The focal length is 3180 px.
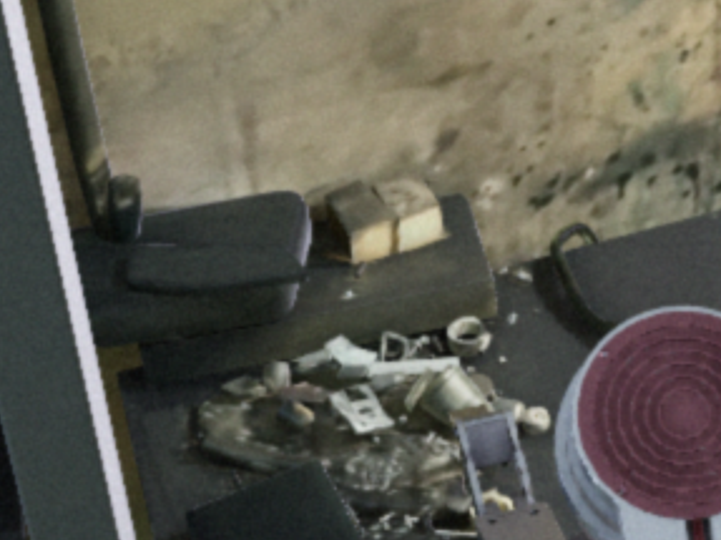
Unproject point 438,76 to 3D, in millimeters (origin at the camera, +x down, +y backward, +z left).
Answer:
(-129, -2126, -52)

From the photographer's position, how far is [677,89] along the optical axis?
219.1 centimetres

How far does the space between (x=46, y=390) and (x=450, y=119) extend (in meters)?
0.810

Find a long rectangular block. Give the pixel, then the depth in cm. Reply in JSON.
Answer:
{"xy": [463, 275], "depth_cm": 211.5}

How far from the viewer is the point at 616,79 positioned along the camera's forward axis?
2.170 metres

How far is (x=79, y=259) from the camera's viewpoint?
2.103 m

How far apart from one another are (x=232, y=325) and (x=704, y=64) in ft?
1.228

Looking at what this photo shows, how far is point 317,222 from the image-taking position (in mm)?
2180

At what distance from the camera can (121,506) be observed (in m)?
1.543

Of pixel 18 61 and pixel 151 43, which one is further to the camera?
pixel 151 43

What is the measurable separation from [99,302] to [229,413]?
0.367ft

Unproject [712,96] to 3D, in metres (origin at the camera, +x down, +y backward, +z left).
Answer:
(-0.119, -2.204, -0.241)

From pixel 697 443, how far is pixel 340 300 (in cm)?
79.8

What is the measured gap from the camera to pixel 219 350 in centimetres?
210.7

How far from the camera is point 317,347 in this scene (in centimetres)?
211.8

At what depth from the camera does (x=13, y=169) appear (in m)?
1.296
